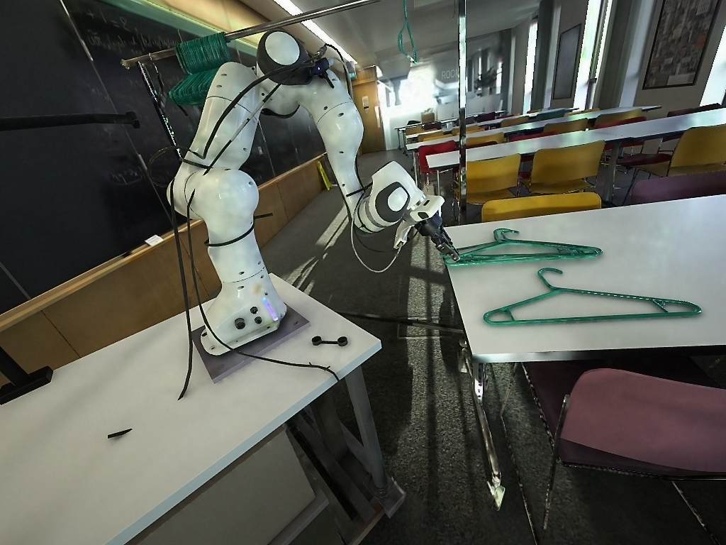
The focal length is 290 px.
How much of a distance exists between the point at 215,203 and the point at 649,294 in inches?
37.85

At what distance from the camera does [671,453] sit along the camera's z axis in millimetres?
543

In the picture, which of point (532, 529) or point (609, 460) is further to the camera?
point (532, 529)

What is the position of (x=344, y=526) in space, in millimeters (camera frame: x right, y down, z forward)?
(-60, 807, 917)

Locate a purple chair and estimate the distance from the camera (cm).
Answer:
[586, 411], 57.6 cm

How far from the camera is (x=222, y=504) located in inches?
21.70

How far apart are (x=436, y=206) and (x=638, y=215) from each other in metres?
0.83

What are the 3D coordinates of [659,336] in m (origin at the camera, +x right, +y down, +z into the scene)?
(0.571, 0.123, 0.556)

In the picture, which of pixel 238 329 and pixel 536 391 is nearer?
pixel 238 329

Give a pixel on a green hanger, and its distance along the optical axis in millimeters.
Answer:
[651, 299], 638 millimeters

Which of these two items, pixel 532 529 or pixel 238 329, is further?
pixel 532 529

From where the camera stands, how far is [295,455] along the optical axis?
0.64 metres

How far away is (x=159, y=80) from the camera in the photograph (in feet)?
4.21

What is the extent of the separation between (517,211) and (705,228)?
60.7 centimetres

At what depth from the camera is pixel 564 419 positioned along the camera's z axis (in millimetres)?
613

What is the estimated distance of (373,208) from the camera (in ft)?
2.38

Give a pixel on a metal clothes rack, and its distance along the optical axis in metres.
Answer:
(462,17), 1.082 metres

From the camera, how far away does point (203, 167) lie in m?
0.63

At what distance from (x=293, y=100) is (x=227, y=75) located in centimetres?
14.6

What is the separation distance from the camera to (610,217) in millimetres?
1046
